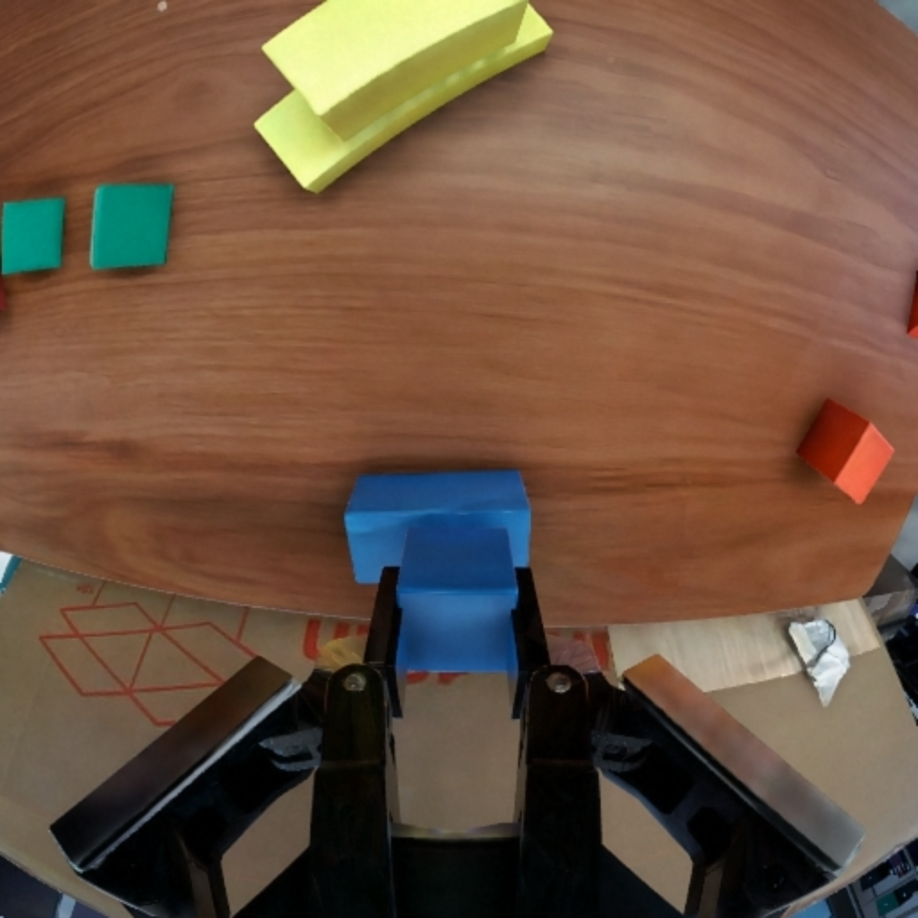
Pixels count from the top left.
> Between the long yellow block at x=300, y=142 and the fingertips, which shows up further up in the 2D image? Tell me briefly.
The long yellow block at x=300, y=142 is further up in the 2D image.
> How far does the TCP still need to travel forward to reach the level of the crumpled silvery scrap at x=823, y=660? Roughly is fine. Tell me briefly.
Looks like 3 cm.
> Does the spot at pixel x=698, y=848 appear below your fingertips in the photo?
Yes.
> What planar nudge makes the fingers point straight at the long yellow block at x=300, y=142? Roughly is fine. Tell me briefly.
You'd go 5 cm to the left and 13 cm up.
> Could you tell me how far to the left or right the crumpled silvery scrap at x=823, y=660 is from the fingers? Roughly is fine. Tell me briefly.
About 23 cm to the right.
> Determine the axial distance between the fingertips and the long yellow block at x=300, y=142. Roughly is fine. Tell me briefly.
Something like 3 cm.
